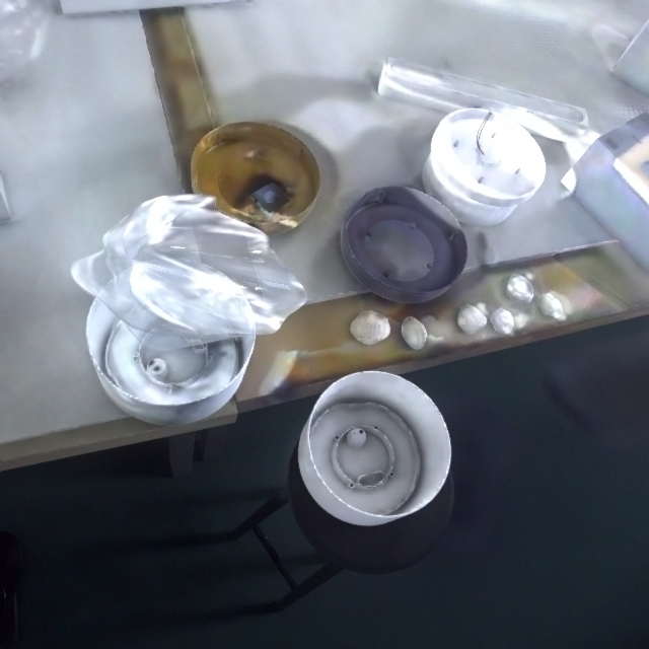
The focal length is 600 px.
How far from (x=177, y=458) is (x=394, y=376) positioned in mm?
637

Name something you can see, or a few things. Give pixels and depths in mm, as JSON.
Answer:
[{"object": "white cylinder", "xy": [471, 165], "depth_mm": 858}, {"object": "long narrow bar", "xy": [398, 85], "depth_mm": 954}, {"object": "dark purple-grey disc", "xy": [402, 263], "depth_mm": 823}, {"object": "crumpled clear plastic bag", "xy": [188, 266], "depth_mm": 592}, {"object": "white shell", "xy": [389, 429], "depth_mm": 792}]

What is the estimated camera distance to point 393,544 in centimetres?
72.9

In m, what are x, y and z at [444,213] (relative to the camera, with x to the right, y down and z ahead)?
(0.171, -0.158, 0.850)

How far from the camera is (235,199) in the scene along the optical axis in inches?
31.89

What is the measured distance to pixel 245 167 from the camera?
838mm

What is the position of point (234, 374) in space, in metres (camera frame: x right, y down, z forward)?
(-0.105, 0.059, 0.701)

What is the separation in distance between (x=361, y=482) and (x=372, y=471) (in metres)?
0.021

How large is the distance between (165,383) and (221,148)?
14.15 inches

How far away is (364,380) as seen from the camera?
75.4 centimetres

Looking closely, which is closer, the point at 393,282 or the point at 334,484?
the point at 334,484

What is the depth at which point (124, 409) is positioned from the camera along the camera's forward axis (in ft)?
2.124

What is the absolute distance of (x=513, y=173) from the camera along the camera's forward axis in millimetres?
870

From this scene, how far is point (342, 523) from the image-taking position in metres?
0.727

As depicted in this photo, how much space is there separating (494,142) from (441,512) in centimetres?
53.6

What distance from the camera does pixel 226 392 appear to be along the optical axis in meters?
0.640

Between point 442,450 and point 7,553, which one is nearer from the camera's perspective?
point 442,450

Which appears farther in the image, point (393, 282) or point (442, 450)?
point (393, 282)
